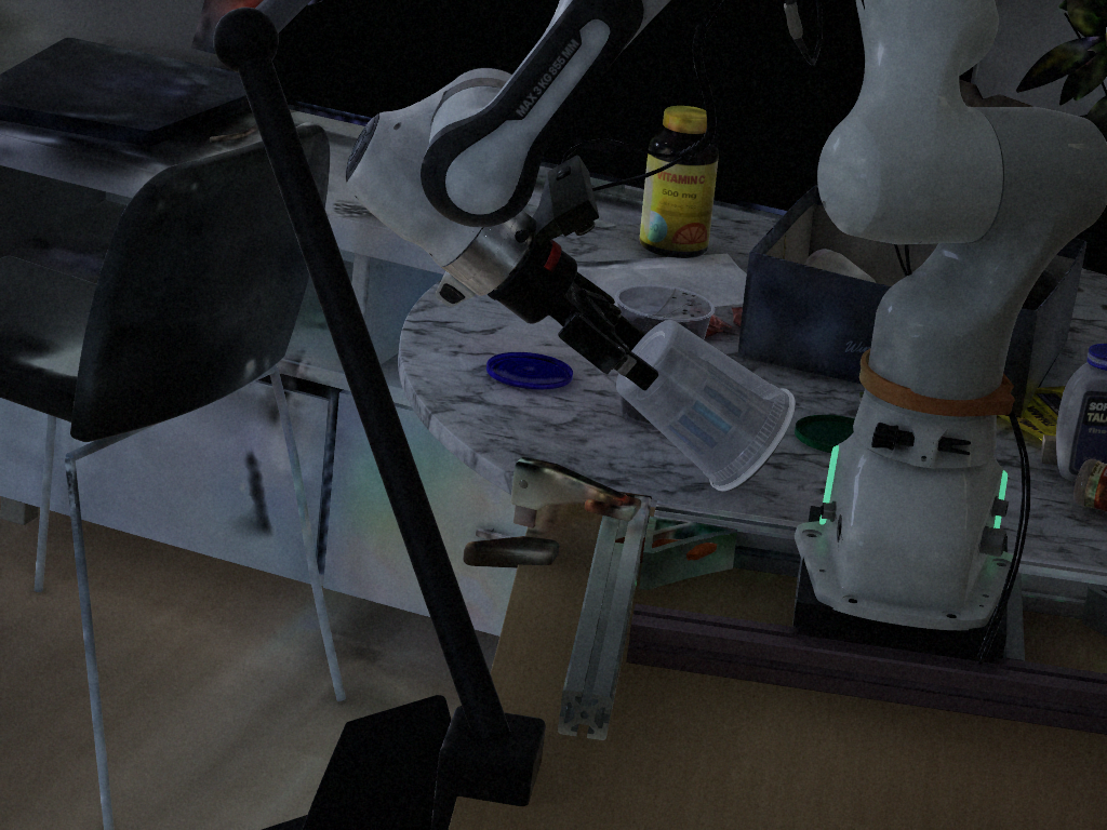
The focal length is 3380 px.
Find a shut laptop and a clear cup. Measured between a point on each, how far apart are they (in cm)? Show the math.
Shut laptop: pixel (54, 95), depth ≈ 450.2 cm
Clear cup: pixel (711, 422), depth ≈ 314.7 cm
Offset in the image plane ≈ 91.9 cm
Depth offset = 450.2 - 314.7 = 135.5 cm
Distance = √(offset in the image plane² + depth offset²) = √(91.9² + 135.5²) = 163.7 cm
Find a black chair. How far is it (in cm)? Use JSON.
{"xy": [67, 343], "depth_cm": 406.0}
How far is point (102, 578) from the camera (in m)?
4.612
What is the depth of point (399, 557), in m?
4.363
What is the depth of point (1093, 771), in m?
2.643
